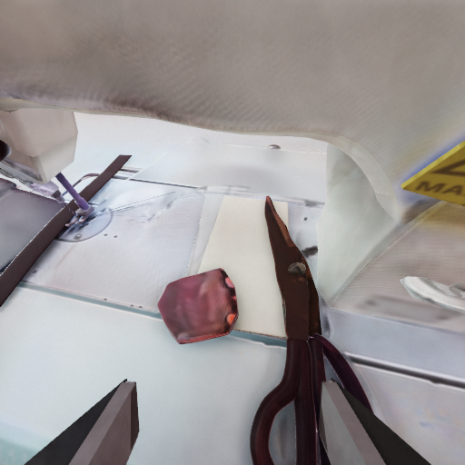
the dark red block forward separation from the gripper tips along the approach axis ... 62 millimeters
finger alignment to the flat strip @ x=12, y=281 ... left by 214 millimeters and up by 20 millimeters
Up or down in image to aim the jaws at the dark red block ... up
claw tip to the spot at pixel x=380, y=275 distance ... 108 millimeters
gap fingertips the spot at pixel x=353, y=241 ... 108 millimeters
the dark red block lateral position vs fingertips ... left by 34 millimeters
